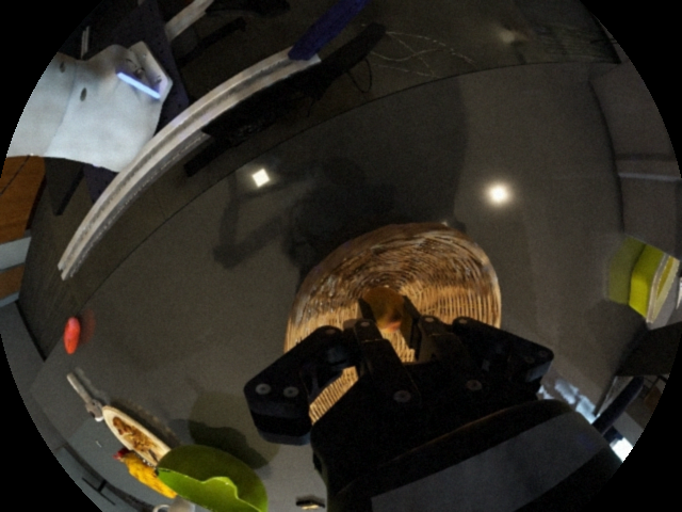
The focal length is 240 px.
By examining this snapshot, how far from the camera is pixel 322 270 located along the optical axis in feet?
0.447

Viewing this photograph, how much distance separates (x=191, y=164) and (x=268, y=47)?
735 mm

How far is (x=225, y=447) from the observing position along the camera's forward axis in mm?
258

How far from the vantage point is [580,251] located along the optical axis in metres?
0.194

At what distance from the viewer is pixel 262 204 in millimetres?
184

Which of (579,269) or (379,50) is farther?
(379,50)

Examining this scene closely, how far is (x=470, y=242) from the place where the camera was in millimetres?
131

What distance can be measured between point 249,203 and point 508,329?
28.9cm

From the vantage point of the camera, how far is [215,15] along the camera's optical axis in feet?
0.644

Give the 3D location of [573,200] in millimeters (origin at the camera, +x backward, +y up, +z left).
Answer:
(-181, 65, -270)

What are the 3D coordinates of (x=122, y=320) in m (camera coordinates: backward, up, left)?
(-0.210, -0.083, 0.281)

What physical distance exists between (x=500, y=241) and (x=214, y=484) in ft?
1.899

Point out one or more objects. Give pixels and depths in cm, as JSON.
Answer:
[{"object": "green mixing bowl", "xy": [225, 490], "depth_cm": 25.2}]

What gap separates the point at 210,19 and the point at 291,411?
1.843m

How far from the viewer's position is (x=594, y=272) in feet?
0.658

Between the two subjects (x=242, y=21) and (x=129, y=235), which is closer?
(x=242, y=21)

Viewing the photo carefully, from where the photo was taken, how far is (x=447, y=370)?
7.5 cm
